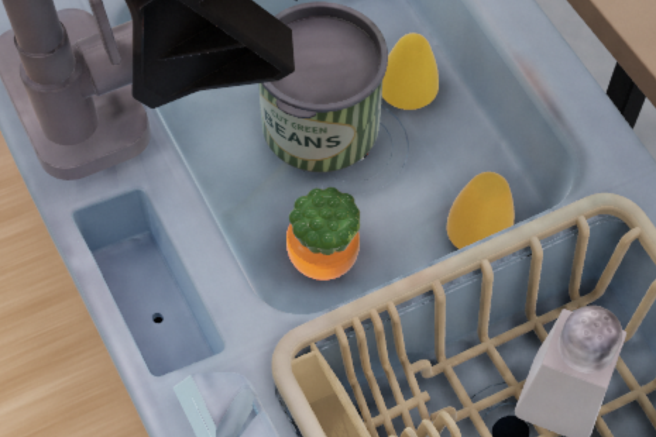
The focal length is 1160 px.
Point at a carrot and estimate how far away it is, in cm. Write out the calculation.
Pixel: (322, 214)
Edge pixels: (323, 190), (323, 280)
Span in the image = 280 - 190 = 90 px
Physical span ≈ 4.5 cm
Distance from the camera = focal length · physical span / span in the image = 1160 · 4.5 / 90 = 58.0 cm
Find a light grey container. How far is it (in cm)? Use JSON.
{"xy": [598, 340], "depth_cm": 47.0}
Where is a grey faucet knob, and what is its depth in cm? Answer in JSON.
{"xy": [116, 44], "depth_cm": 49.7}
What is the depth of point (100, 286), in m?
0.51
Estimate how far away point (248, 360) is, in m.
0.50
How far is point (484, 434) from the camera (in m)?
0.54
